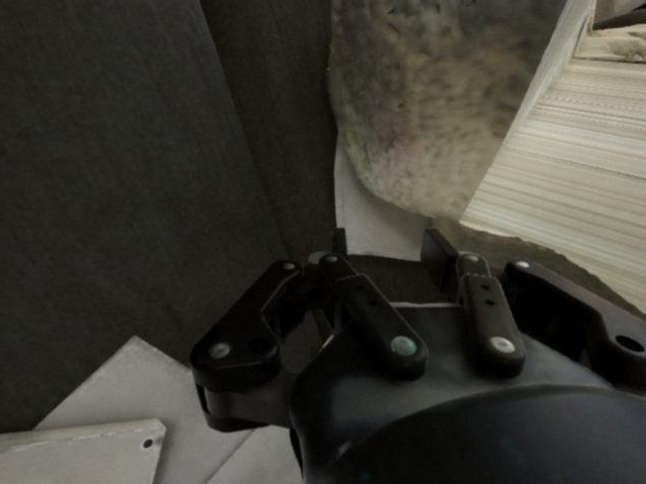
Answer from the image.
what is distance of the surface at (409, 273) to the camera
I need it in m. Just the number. 0.356
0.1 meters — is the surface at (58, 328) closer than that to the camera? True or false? false
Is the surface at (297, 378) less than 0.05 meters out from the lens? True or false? false
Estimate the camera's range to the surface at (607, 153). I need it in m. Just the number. 0.260
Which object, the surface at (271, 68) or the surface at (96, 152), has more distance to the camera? surface at (271, 68)
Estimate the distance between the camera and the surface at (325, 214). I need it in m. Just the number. 0.271
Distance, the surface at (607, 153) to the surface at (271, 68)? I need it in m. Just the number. 0.319
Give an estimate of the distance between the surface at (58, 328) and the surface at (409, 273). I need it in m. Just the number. 0.320
